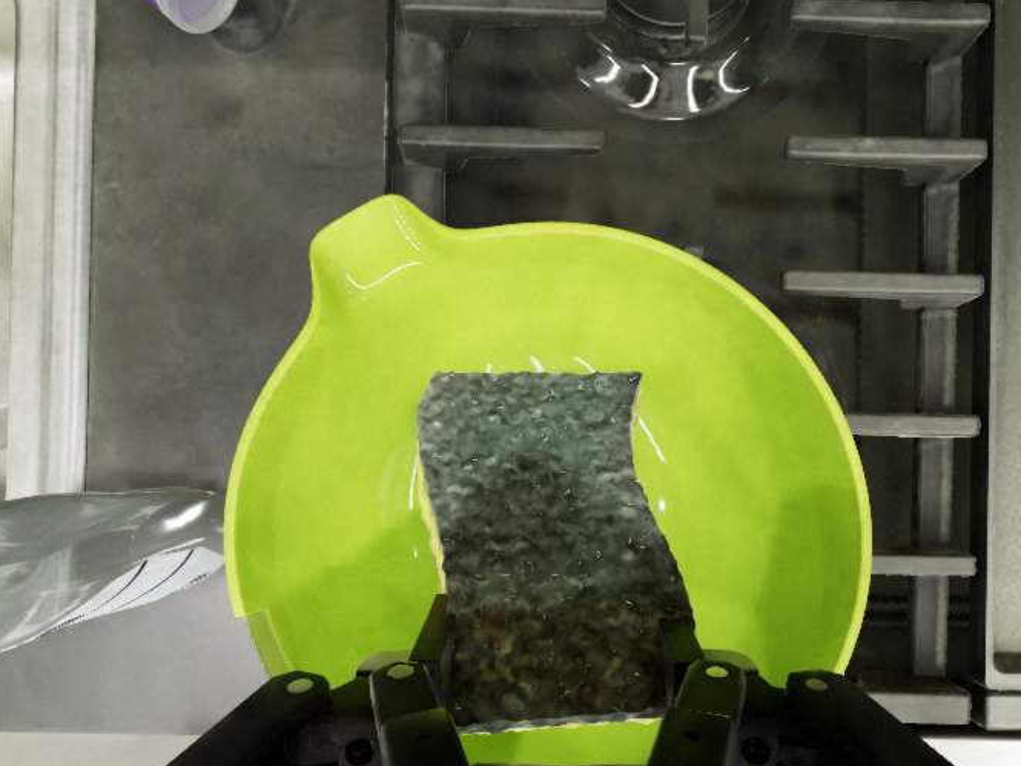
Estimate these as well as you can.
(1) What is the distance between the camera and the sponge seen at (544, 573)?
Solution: Approx. 0.175 meters.
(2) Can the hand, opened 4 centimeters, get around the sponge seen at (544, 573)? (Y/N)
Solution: N.
